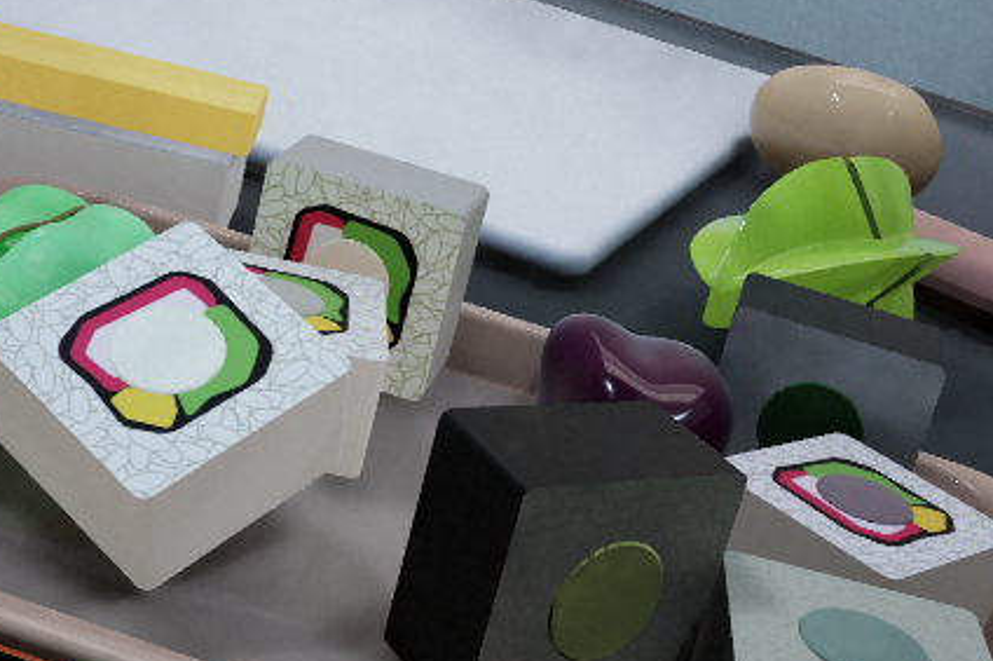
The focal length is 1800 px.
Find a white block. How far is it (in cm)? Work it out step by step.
Position in the image: (188, 437)
Edge pixels: (37, 480), (291, 309)
Apparent size = sqrt((291 - 37)^2 + (480 - 309)^2) = 306 px
Real size: about 4.3 cm
Distance from the camera = focal length * real size / apparent size = 1800 * 4.3 / 306 = 25.3 cm
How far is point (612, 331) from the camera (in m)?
0.30
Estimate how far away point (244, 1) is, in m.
0.56
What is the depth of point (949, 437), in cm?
38.6
